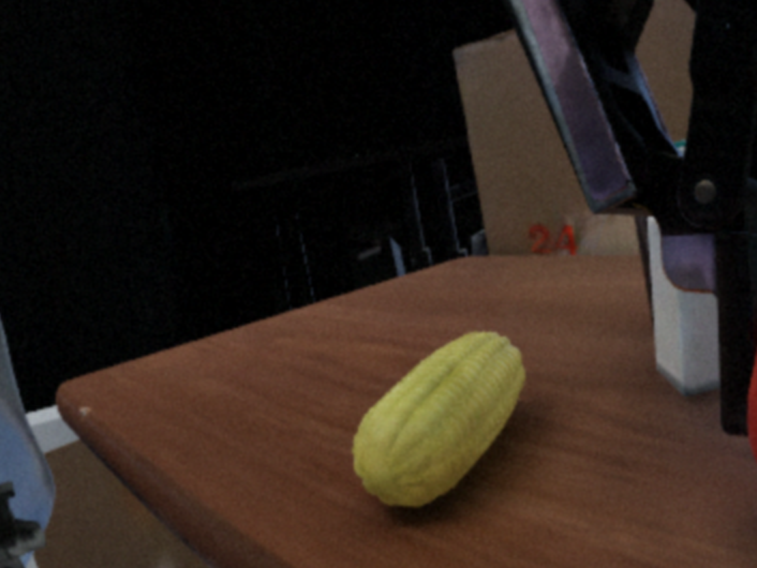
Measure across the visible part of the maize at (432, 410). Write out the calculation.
Physical size: about 3.3 cm
Endpoints: (401, 379), (480, 458)
Size in pixels = sqrt((480 - 401)^2 + (458 - 379)^2) = 112 px
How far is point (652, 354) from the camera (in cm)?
30.2
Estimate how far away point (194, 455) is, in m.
0.275
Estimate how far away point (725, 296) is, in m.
0.136
